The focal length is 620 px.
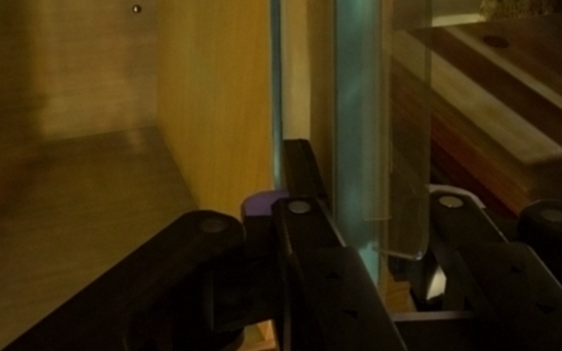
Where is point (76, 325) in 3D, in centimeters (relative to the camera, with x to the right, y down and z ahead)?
(-3.0, 2.2, 9.0)

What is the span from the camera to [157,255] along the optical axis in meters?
0.107

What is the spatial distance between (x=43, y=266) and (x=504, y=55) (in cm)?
47.7

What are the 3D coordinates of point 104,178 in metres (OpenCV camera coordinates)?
(-0.169, 0.002, 0.576)

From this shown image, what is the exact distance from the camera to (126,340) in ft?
0.299

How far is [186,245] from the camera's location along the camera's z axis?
0.111 meters

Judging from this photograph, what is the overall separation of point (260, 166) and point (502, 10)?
0.488 meters

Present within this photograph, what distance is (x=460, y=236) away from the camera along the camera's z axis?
11.5 cm

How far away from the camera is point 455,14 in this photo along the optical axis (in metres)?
0.760

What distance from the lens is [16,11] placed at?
1.705 feet

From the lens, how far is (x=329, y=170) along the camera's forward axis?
16.2cm

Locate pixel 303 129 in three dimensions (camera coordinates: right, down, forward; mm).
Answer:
(6, -15, 195)

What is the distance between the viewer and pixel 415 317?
100 mm

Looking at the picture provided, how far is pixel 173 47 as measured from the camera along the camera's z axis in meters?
0.550
